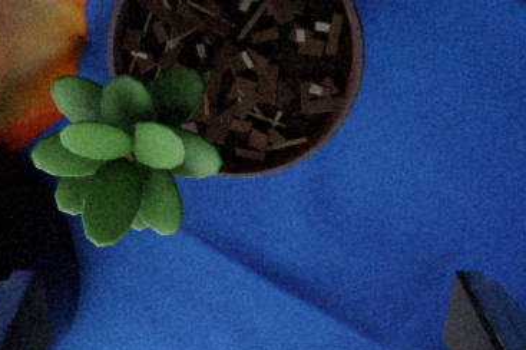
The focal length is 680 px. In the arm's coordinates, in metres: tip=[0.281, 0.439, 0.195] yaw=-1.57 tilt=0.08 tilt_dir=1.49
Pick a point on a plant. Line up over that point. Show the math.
Plant: at (136, 135)
Spot straight below the gripper: (265, 81)
Error right in the picture ≈ -0.043 m
Error up in the picture ≈ 0.002 m
Picture right, in the arm's axes = (cos(yaw), sin(yaw)) = (cos(-1.57), sin(-1.57)) = (0.001, -1.000)
Picture up, in the arm's axes = (-sin(yaw), cos(yaw)) = (1.000, 0.001)
Move = error right × picture right + error up × picture up = -0.043 × (0.001, -1.000) + 0.002 × (1.000, 0.001) = (0.002, 0.043) m
Target = tip + move = (0.281, 0.439) + (0.002, 0.043) = (0.283, 0.482) m
Distance to move = √(0.002² + 0.043²) = 0.043 m
Already lined up (within 0.02 m)? 0.043 ≥ 0.02, so no
